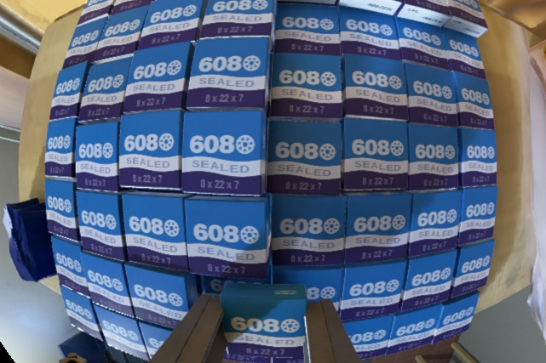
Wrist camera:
The up/down offset of the small blue box located at (180, 18) from the tool axis, in the gripper's frame, is 14.7 centimetres up.
Relative to my fingers, the small blue box located at (180, 18) is on my left.
Centering the tool tip on the stacked blue box located at (145, 233) calls for a sideways translation of 5.7 centimetres left.
To be level with the small blue box located at (180, 18), the gripper must still advance 1.2 centimetres.
Looking through the wrist camera, the vertical separation between the gripper's forward line and the stacked blue box located at (145, 233) is 3.7 centimetres up.
